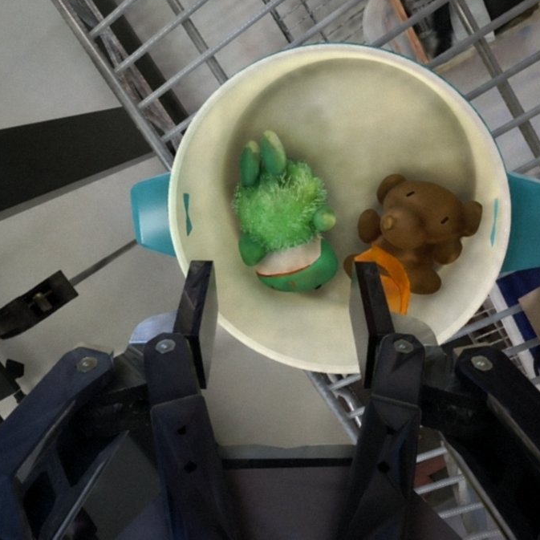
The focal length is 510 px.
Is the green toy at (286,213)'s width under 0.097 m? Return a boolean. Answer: true
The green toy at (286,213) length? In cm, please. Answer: 7.2
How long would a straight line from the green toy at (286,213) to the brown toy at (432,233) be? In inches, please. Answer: 2.4
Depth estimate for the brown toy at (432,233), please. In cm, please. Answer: 20.9
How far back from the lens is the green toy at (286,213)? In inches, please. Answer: 8.5
